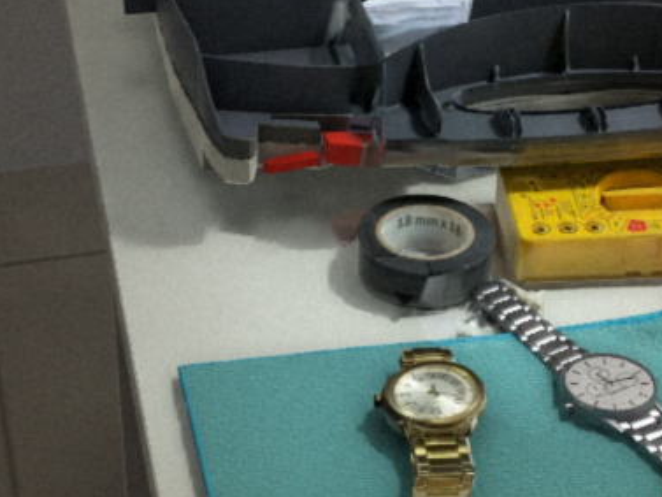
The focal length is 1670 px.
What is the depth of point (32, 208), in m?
2.13
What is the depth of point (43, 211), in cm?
212.1
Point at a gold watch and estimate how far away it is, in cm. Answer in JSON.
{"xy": [439, 453], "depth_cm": 61.8}
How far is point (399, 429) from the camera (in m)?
0.63
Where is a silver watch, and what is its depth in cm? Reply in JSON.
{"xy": [597, 380], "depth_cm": 66.1}
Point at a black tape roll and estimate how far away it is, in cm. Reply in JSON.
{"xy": [397, 276], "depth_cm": 71.2}
